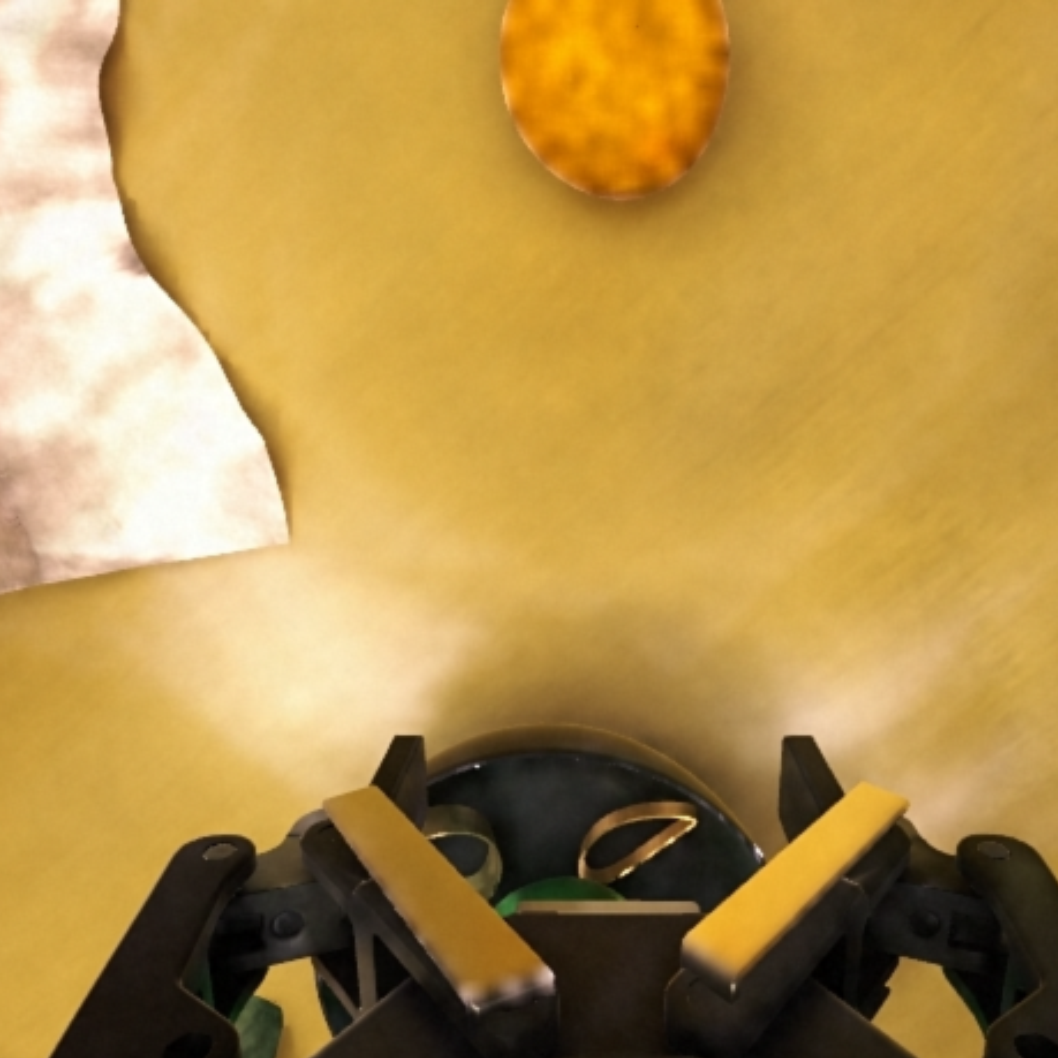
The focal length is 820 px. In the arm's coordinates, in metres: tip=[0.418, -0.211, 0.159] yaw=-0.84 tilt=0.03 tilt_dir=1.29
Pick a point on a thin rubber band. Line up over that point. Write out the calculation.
Thin rubber band: pixel (690, 819)
Spot straight below the gripper: (601, 608)
Error right in the image ≈ 0.034 m
Error up in the image ≈ -0.077 m
Image right, in the arm's axes = (cos(yaw), sin(yaw)) = (cos(-0.84), sin(-0.84)) = (0.667, -0.745)
Image up, in the arm's axes = (-sin(yaw), cos(yaw)) = (0.745, 0.667)
Move = error right × image right + error up × image up = 0.034 × (0.667, -0.745) + (-0.077) × (0.745, 0.667) = (-0.035, -0.077) m
New position = tip + move = (0.418, -0.211) + (-0.035, -0.077) = (0.383, -0.288) m
Distance to move = √((-0.035)² + (-0.077)²) = 0.085 m
Lined up before the move (within 0.02 m)? 0.085 ≥ 0.02, so no
